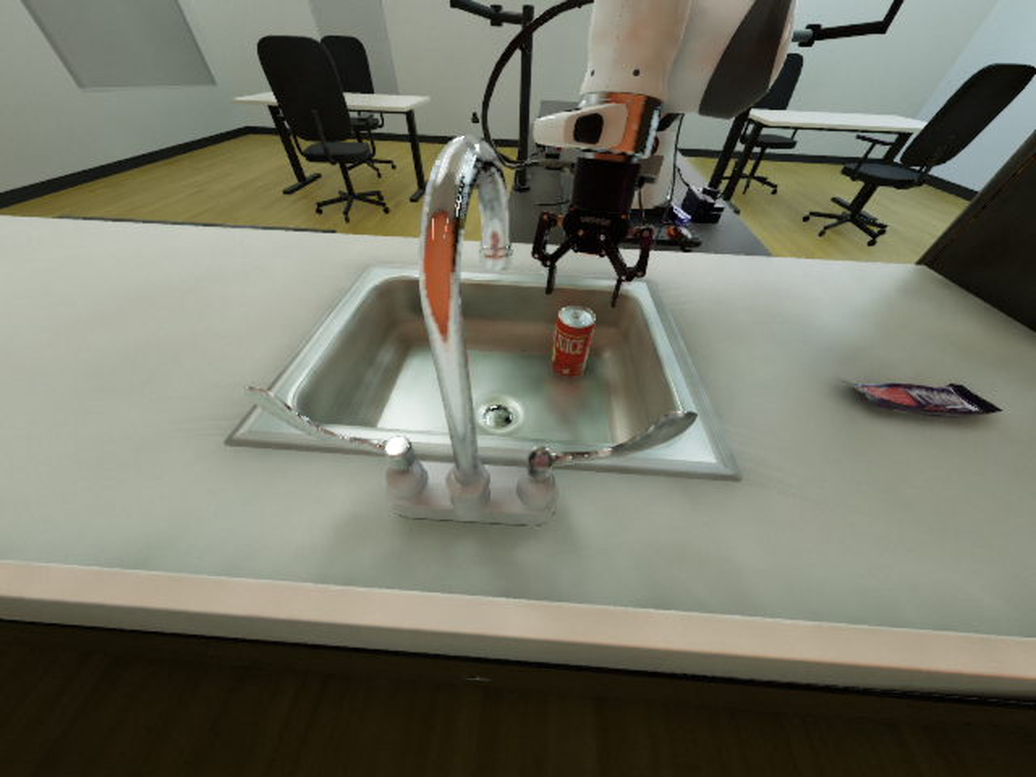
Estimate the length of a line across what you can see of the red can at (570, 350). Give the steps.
Physical span ≈ 11.1 cm
Endpoints: (567, 376), (577, 305)
Apparent span = √((577 − 567)² + (376 − 305)²) = 72 px
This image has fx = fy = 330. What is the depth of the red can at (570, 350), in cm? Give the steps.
Depth = focal length × physical span / apparent span = 330 × 11.1 / 72 = 50.9 cm
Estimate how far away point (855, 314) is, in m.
0.49
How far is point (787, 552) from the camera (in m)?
0.26
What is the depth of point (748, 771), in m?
0.75
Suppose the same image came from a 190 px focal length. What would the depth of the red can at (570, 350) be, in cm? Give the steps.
Depth = focal length × physical span / apparent span = 190 × 11.1 / 72 = 29.3 cm
